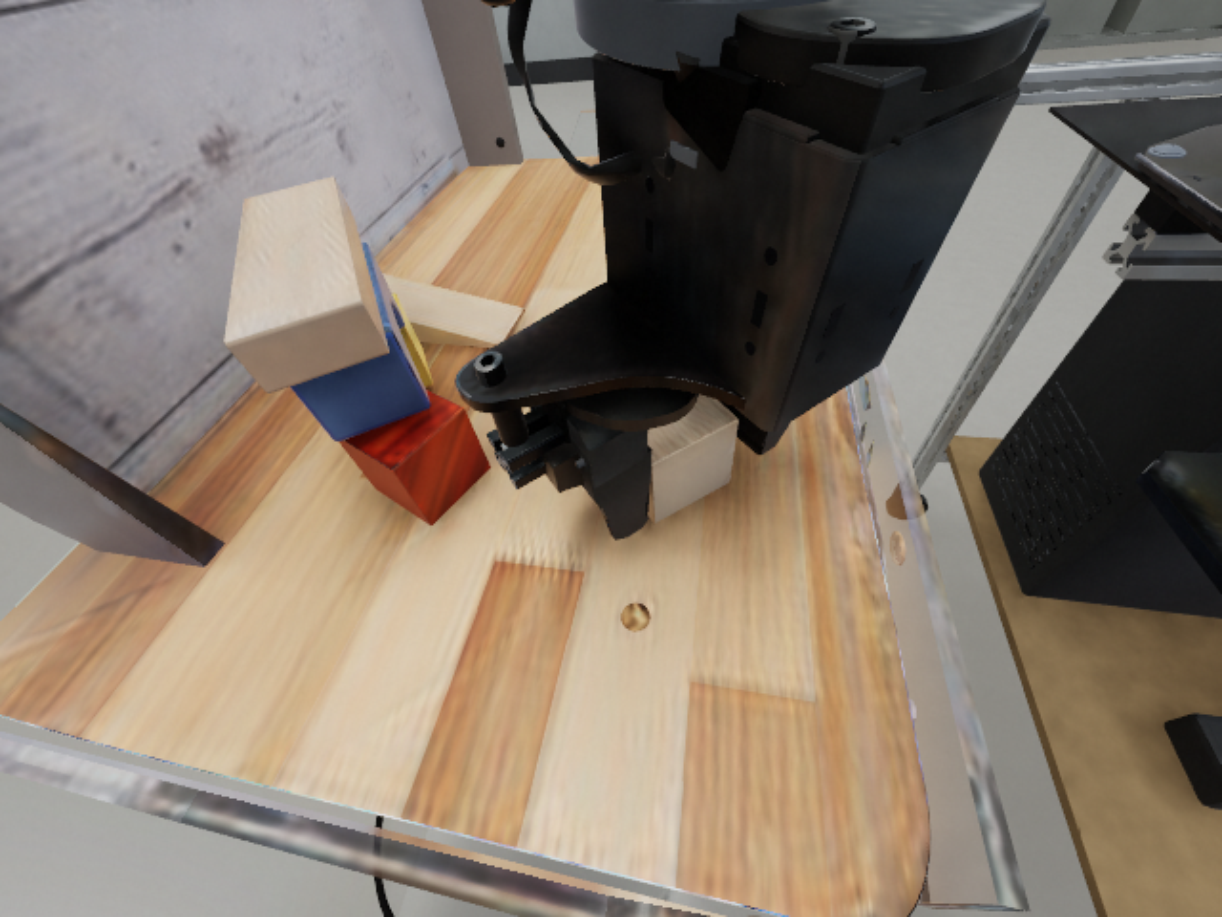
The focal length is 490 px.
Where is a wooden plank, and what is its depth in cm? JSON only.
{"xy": [302, 228], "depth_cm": 13.6}
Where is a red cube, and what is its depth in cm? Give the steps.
Pixel: (440, 461)
Edges: (397, 420), (458, 498)
Apparent size = √((458 − 397)² + (498 − 420)²) = 99 px
Real size ≈ 3.2 cm
Distance from the camera = focal length × real size / apparent size = 490 × 3.2 / 99 = 15.8 cm
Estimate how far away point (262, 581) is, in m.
0.150
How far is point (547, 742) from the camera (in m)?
0.114
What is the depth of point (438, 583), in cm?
14.3
